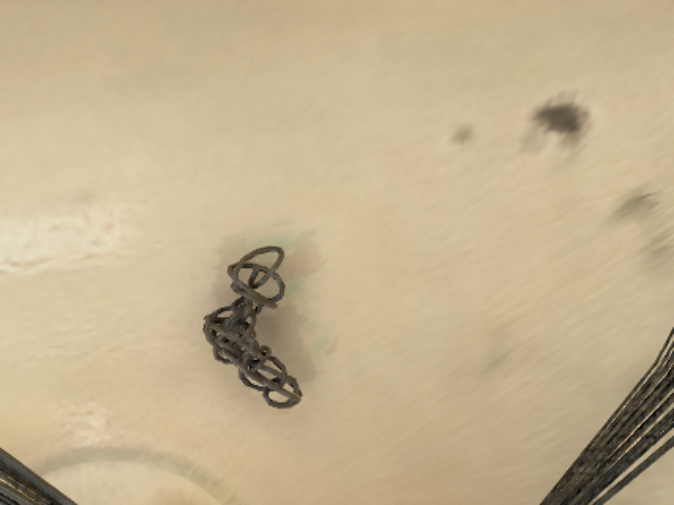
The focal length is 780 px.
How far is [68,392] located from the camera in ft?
0.500

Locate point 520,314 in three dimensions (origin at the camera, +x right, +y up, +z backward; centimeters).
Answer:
(3.6, -1.2, -15.2)

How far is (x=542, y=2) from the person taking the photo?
0.135m

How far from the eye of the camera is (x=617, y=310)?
15.2cm

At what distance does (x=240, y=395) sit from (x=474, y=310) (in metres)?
0.049

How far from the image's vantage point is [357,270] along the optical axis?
0.493ft

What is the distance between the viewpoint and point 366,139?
144mm

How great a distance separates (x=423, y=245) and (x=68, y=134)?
6.8cm

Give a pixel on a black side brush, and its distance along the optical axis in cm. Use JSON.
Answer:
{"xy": [584, 469], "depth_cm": 9.7}

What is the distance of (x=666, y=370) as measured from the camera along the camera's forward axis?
9.2cm

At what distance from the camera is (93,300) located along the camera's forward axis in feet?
0.490

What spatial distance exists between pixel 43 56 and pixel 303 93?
0.144 ft

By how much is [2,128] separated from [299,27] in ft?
0.180

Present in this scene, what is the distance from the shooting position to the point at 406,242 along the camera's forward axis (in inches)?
5.90

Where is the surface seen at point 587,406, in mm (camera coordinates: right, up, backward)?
(48, -30, -151)
